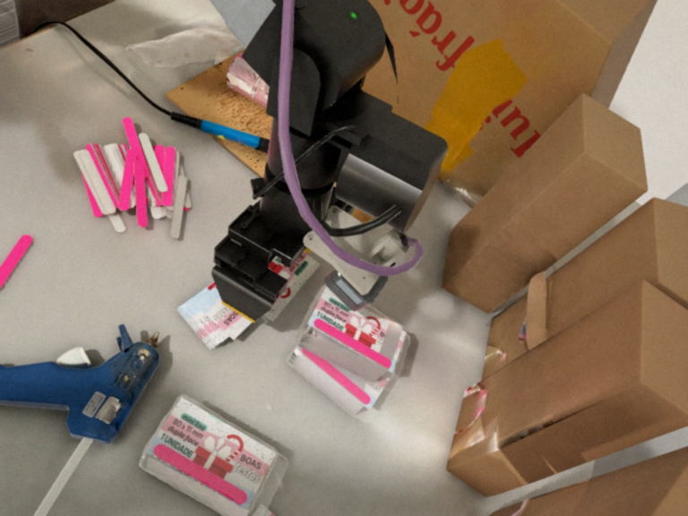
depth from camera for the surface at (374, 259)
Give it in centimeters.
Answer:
Around 49.8 cm.
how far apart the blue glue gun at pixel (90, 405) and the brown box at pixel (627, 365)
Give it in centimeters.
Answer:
Around 39.7 cm.
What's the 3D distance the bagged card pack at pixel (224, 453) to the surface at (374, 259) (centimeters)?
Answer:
Around 19.7 cm.
